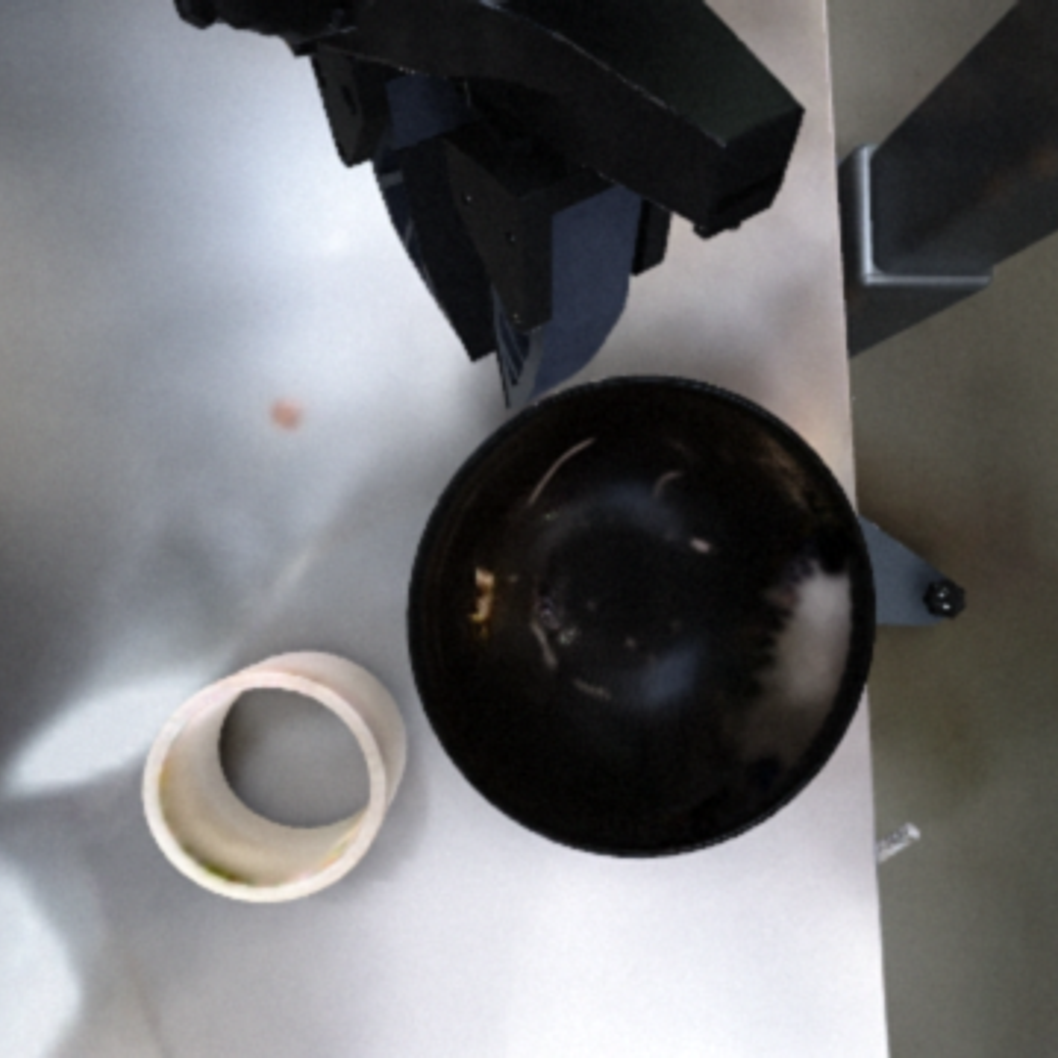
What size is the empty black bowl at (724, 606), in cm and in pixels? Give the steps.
True size ≈ 18.0 cm
Edge pixels: (640, 373), (640, 857)
Apparent size = 857 - 373 = 484 px
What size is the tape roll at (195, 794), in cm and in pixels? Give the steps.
True size ≈ 9.0 cm
Edge pixels: (228, 676), (331, 884)
Apparent size = sqrt((331 - 228)^2 + (884 - 676)^2) = 232 px
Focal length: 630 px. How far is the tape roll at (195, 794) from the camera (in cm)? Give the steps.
Distance from the camera = focal length * true size / apparent size = 630 * 9.0 / 232 = 24.4 cm
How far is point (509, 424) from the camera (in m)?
0.23
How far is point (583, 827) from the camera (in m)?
0.24
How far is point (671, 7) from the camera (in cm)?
9.3
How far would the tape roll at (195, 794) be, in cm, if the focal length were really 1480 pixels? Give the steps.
Distance from the camera = focal length * true size / apparent size = 1480 * 9.0 / 232 = 57.4 cm
